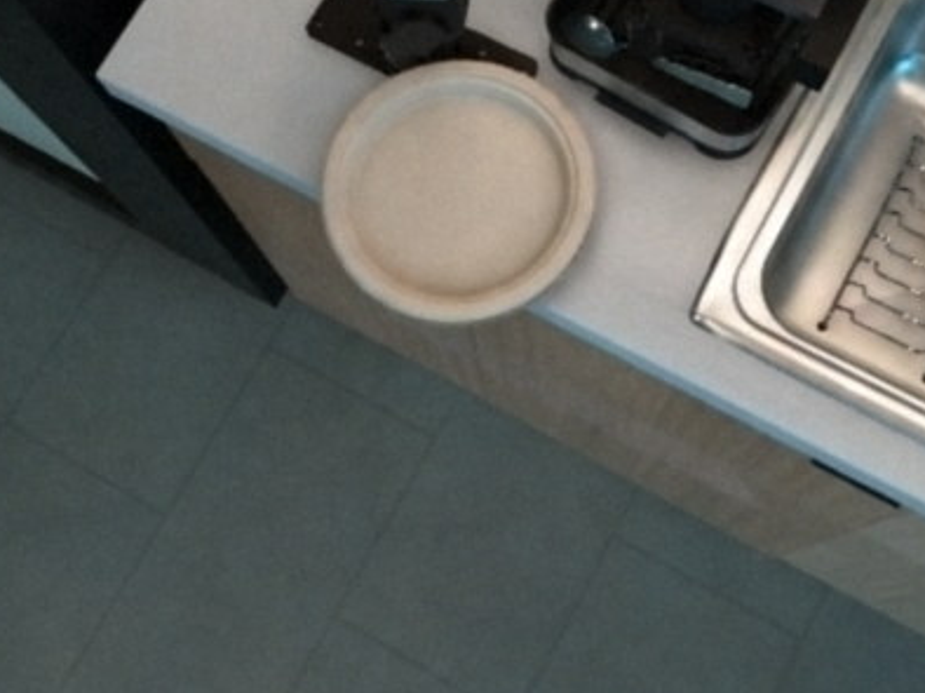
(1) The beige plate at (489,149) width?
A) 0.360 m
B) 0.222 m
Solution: B) 0.222 m
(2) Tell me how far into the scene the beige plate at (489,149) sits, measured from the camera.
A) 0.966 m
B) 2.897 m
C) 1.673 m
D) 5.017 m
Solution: A) 0.966 m
